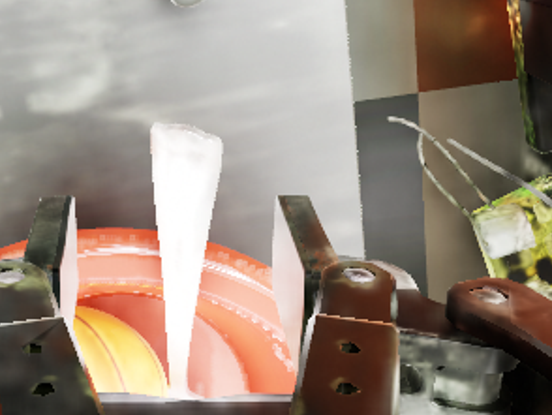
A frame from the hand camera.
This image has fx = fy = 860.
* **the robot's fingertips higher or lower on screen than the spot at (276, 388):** Higher.
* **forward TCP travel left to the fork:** 3.7 cm.
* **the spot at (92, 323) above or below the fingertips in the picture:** Below.
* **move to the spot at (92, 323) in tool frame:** Left: 2.4 cm, then down: 6.5 cm, then forward: 7.8 cm.
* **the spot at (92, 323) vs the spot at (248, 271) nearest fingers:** The spot at (248, 271).
